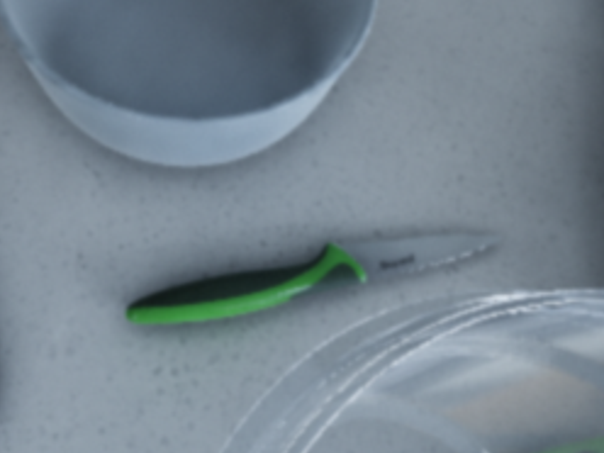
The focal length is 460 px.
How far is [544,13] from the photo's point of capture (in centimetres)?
35.6

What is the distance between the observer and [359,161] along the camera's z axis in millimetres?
274

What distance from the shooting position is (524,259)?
0.28m

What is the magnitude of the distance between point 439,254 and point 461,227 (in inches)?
1.03

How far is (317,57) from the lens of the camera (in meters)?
0.27

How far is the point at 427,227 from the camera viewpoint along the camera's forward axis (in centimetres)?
27.0

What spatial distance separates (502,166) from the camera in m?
0.30

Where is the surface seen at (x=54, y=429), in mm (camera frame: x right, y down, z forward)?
(-112, 92, 177)

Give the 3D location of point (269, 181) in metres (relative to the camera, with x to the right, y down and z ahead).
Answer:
(-0.024, -0.023, 0.254)

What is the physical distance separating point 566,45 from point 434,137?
4.83 inches

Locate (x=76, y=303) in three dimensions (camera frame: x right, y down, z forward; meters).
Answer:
(-0.112, 0.038, 0.200)

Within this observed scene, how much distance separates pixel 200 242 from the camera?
0.753 ft

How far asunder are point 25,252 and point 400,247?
0.630ft

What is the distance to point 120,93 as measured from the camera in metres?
0.24

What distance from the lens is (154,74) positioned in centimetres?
25.1
